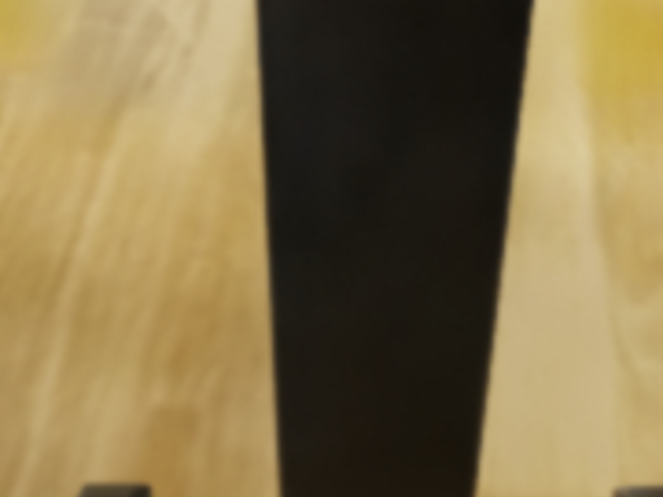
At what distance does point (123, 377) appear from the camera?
0.281 metres

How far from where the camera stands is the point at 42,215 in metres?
0.316

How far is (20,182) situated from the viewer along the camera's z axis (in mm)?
324

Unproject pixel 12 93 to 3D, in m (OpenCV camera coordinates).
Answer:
(-0.081, -0.039, 0.348)

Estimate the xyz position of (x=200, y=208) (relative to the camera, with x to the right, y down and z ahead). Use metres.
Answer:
(-0.030, -0.009, 0.317)

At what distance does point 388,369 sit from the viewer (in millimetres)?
126

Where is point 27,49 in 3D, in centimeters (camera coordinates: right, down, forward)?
(-8.0, -5.3, 36.1)

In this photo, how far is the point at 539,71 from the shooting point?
1.161 feet

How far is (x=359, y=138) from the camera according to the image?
0.107 m

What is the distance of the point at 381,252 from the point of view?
0.379 ft

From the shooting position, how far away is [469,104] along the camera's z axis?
104mm

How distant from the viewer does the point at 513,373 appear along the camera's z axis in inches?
11.09

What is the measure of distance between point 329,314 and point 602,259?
0.194 m
